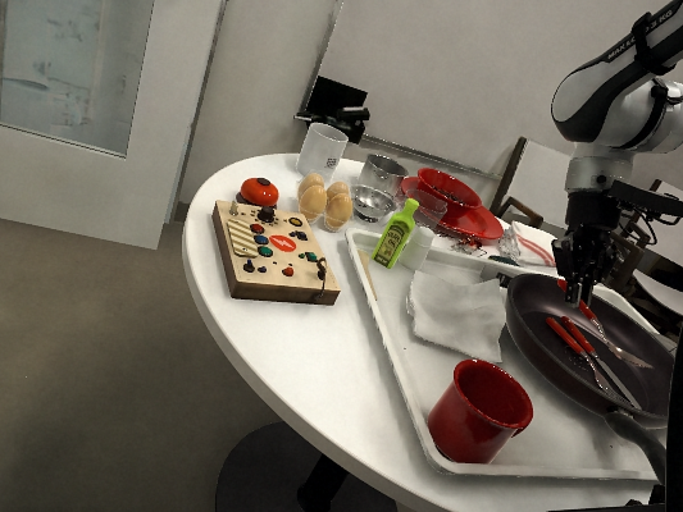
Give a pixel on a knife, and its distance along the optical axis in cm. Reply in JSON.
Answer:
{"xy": [565, 321], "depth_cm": 88.3}

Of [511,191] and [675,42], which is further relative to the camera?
[511,191]

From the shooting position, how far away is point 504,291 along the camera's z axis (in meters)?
0.777

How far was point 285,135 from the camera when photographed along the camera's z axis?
6.229 feet

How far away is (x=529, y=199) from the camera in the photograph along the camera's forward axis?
216.6 cm

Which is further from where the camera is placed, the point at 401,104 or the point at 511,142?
the point at 511,142

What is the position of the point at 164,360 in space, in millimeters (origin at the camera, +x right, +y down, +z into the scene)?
(-509, 300, 1426)

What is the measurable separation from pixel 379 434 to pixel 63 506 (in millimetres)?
853

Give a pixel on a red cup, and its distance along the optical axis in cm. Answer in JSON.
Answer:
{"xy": [470, 430], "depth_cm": 50.6}

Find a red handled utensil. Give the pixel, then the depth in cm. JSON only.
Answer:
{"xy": [618, 353], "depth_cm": 69.9}

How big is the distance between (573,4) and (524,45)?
214mm

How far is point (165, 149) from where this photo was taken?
1608mm

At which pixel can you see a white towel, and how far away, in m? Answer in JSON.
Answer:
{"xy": [478, 324], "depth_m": 0.723}

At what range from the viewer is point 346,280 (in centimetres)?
75.5

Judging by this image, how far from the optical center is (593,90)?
24.25 inches

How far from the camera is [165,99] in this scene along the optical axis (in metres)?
1.517

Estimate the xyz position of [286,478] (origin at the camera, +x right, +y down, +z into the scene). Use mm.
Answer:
(-139, 559, 1249)

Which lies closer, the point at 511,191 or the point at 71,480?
the point at 71,480

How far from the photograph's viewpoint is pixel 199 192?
2.641 ft

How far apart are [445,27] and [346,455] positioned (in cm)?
168.3

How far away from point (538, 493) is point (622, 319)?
0.472 m

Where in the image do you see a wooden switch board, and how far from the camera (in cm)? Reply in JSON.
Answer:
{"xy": [268, 254], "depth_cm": 67.8}
